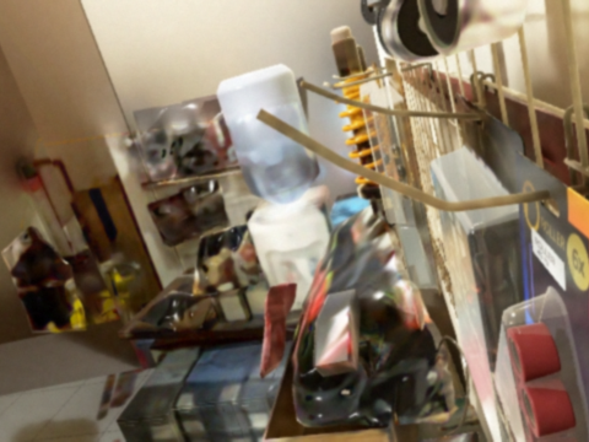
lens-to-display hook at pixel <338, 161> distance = 0.153 m
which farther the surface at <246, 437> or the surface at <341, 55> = the surface at <246, 437>
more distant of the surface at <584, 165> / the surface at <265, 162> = the surface at <265, 162>
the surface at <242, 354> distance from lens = 1.755 m
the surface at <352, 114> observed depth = 0.825 m
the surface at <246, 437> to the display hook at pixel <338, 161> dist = 1.574 m
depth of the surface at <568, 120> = 0.154 m
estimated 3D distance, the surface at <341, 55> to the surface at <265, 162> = 0.722 m
